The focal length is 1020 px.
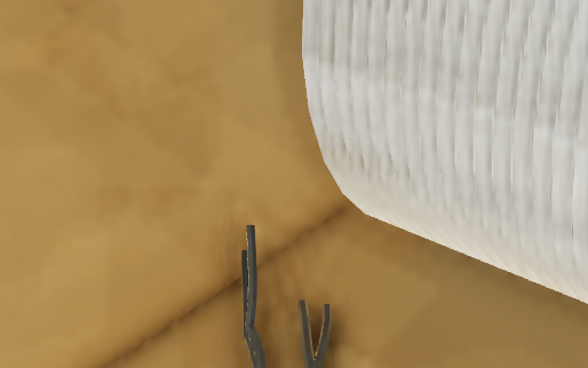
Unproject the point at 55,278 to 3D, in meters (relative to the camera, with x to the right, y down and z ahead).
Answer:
(-0.074, 0.029, 0.315)

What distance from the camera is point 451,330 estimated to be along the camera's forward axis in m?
0.35

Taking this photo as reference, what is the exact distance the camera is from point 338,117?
0.32 m

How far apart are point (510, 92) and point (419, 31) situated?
31mm

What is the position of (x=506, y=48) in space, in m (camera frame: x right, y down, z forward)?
(0.054, -0.035, 0.263)

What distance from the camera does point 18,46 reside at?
278 mm

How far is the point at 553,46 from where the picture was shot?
25.5 cm

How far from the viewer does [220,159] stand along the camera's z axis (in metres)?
0.36

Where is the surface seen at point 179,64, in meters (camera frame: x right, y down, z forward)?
(-0.036, -0.038, 0.326)

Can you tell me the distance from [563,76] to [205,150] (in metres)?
0.14

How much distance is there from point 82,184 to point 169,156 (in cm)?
3.5

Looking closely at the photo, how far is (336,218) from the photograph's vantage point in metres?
0.42

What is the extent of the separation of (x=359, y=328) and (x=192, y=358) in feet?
0.20

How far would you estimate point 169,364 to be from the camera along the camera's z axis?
1.134ft

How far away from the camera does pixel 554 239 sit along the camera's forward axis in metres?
0.29

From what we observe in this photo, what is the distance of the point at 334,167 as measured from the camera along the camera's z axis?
339mm
